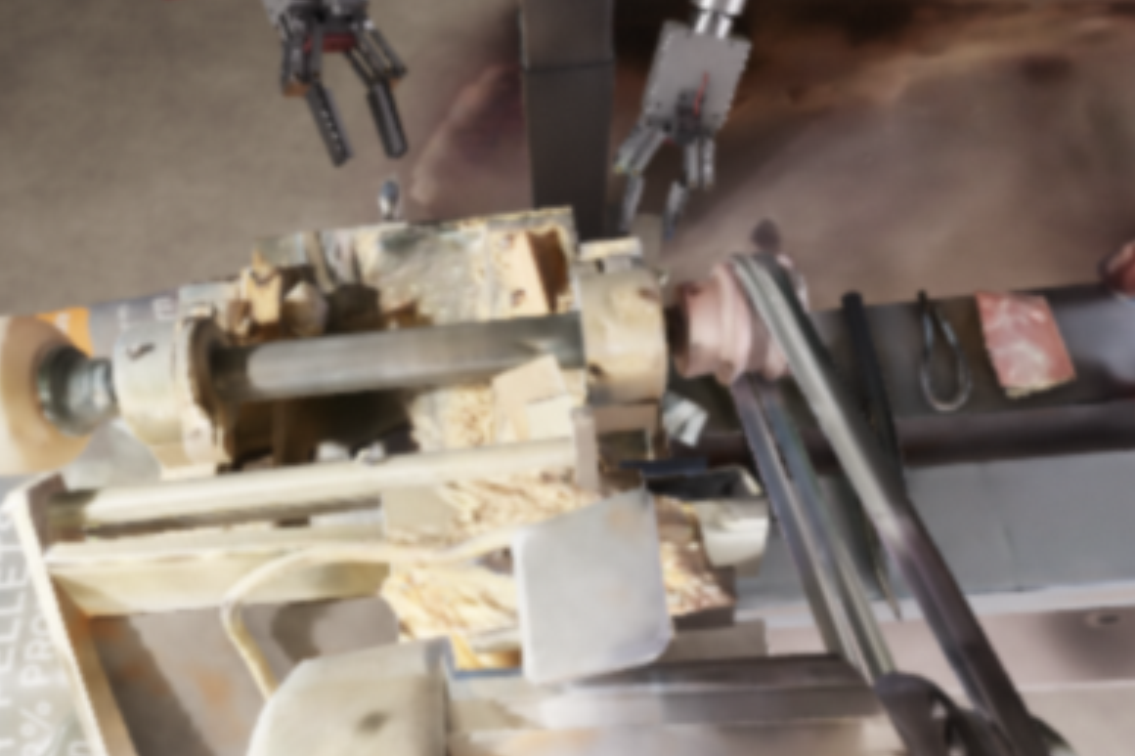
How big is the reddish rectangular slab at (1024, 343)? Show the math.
True size: about 12.2 cm
Opposite edges: (1008, 293), (1040, 389)
Apparent size = sqrt((1040 - 1008)^2 + (389 - 293)^2) = 101 px
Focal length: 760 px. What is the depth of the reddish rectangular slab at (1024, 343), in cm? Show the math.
Distance from the camera = focal length * true size / apparent size = 760 * 12.2 / 101 = 91.8 cm
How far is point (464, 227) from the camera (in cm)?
73.0
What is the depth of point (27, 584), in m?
0.859
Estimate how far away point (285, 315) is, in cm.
68.2
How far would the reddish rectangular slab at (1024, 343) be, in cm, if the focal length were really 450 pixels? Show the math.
Distance from the camera = focal length * true size / apparent size = 450 * 12.2 / 101 = 54.4 cm
